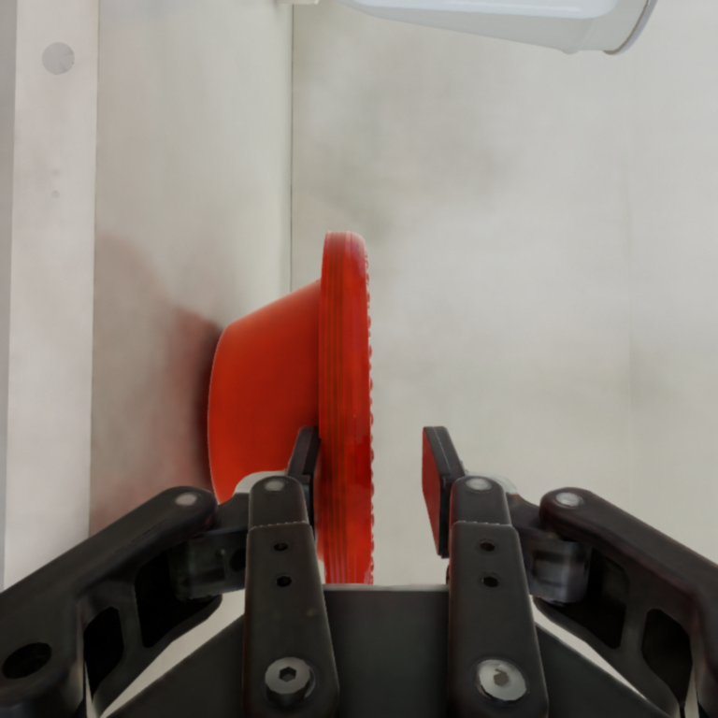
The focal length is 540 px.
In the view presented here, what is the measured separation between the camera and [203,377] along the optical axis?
201 mm

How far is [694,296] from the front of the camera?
0.41 metres

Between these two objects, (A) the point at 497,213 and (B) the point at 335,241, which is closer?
(B) the point at 335,241

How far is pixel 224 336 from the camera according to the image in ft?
0.67

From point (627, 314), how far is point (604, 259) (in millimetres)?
45

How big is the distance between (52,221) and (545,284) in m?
0.36

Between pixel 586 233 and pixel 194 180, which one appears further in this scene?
pixel 586 233

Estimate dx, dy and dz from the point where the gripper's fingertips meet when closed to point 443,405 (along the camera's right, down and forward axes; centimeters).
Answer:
(6.0, 0.4, 24.2)

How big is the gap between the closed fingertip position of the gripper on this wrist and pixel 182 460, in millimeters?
63

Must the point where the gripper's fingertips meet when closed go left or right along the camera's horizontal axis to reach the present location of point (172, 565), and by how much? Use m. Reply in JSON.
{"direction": "left", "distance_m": 0.043}

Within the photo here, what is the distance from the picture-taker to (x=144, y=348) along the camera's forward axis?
5.84 inches

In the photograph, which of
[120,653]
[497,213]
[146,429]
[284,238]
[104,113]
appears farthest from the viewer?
[497,213]

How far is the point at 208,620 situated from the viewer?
0.21 metres

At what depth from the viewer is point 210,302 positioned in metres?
0.21

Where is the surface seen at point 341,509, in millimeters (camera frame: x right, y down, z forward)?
(-5, 43, 155)

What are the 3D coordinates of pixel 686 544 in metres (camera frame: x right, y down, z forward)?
(0.245, 0.139, 0.406)

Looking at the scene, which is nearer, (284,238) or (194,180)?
(194,180)

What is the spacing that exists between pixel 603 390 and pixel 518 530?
1.080 feet

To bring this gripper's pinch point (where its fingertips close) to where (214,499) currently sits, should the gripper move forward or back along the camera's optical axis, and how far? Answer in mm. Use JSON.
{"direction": "back", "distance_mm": 52}

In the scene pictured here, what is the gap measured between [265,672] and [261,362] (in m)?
0.13

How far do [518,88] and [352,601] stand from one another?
429 mm

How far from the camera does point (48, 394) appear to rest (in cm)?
12.0

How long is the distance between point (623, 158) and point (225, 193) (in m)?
0.33

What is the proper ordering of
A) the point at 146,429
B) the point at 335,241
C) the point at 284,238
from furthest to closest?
the point at 284,238
the point at 335,241
the point at 146,429

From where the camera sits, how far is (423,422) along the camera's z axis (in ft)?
1.35

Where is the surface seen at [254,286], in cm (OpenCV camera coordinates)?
(-5.5, -3.9, 28.9)

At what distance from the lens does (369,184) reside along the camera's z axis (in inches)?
16.40
